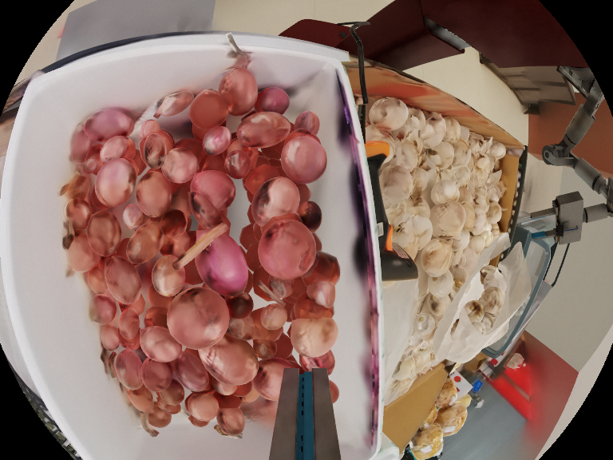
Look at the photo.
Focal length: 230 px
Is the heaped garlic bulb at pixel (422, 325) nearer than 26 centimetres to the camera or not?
No
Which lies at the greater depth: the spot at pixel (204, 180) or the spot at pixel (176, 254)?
The spot at pixel (176, 254)
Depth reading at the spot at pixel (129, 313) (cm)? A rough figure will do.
Around 16 centimetres
